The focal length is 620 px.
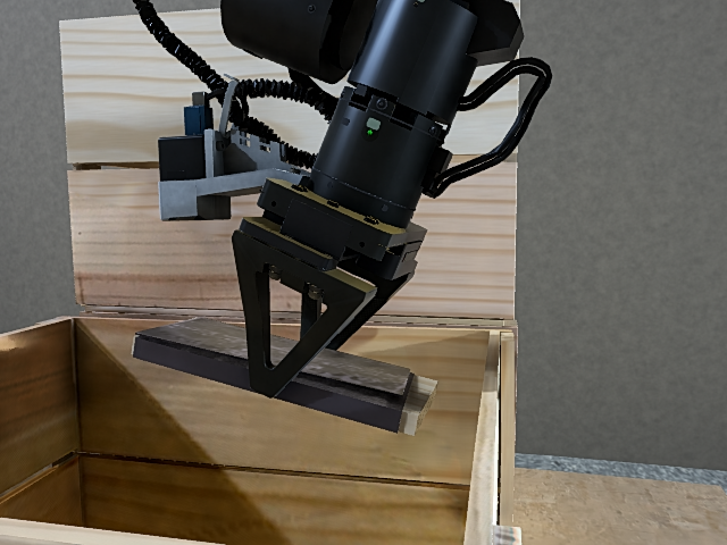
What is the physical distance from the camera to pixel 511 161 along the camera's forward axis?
434 millimetres

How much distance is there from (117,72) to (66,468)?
313 millimetres

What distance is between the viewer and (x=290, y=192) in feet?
0.917

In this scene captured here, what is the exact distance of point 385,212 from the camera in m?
0.300

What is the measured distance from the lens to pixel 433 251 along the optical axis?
0.446 m

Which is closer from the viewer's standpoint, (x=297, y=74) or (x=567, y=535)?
(x=297, y=74)

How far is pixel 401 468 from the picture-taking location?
44.9cm

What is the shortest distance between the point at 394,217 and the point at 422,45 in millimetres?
80

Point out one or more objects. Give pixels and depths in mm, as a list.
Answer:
- dark grey block (367,386): 307 mm

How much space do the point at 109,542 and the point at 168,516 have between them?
1.199 ft

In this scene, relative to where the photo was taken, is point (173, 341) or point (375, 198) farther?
point (173, 341)

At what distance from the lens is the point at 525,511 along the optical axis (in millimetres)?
648

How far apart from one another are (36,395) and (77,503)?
0.108 metres

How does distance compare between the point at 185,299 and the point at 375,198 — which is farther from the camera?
the point at 185,299

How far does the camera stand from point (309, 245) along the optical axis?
10.99 inches

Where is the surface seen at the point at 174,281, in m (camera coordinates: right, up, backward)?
(-0.149, -0.007, -0.492)

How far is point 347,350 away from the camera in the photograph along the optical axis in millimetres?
448

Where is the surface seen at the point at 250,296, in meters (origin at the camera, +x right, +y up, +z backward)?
(-0.053, -0.011, -0.292)
